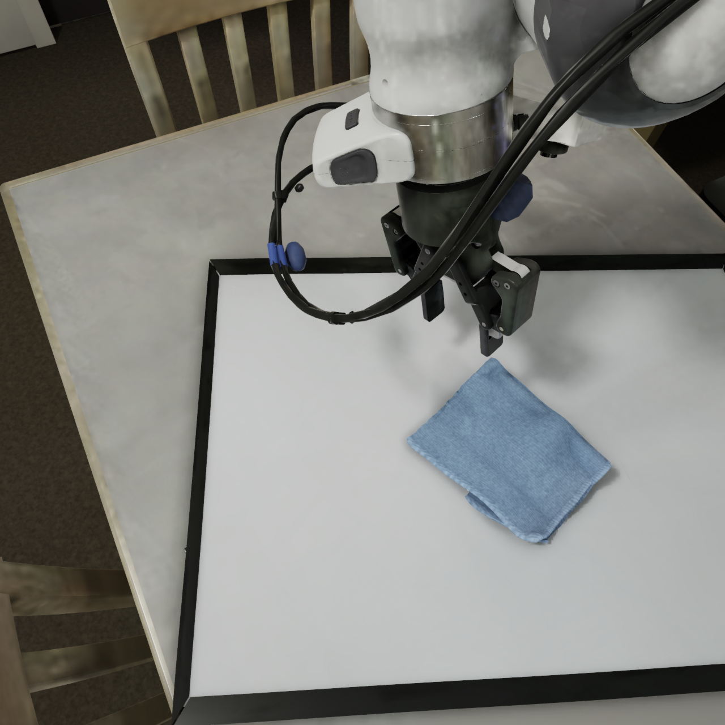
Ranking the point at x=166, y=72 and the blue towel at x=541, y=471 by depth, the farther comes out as the point at x=166, y=72.
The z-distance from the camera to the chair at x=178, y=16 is 0.764 m.
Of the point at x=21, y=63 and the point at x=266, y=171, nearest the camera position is the point at x=266, y=171.
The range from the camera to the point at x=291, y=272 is 0.651 m.
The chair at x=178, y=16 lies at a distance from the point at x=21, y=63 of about 1.483 m.
